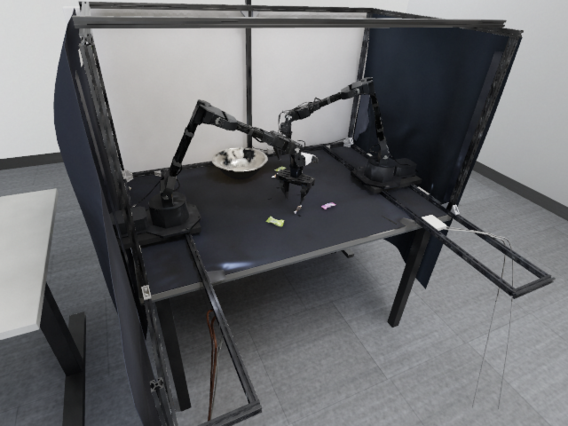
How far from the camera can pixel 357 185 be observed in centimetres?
160.0

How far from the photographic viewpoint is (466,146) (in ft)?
4.342

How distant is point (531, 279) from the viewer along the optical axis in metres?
2.214

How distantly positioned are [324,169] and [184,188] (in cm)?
67.4

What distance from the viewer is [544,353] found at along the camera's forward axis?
1.763 meters

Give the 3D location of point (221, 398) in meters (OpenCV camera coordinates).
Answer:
(-0.269, 0.800, 1.502)

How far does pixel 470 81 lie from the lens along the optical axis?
1.280m

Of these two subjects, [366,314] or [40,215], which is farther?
[366,314]

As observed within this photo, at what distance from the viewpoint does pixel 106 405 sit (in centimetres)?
145.8

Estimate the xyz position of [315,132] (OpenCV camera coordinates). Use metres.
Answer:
(0.170, -0.433, 1.881)

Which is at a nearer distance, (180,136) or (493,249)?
(180,136)

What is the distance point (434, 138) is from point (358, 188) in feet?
1.373

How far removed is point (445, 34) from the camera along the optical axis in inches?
52.88

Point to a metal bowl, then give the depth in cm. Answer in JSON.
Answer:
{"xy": [232, 164], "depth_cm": 168.2}

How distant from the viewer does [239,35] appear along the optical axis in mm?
1462

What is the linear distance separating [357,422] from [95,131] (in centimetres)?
150.7

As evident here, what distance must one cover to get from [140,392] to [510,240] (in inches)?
106.29

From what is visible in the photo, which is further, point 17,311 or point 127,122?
point 127,122
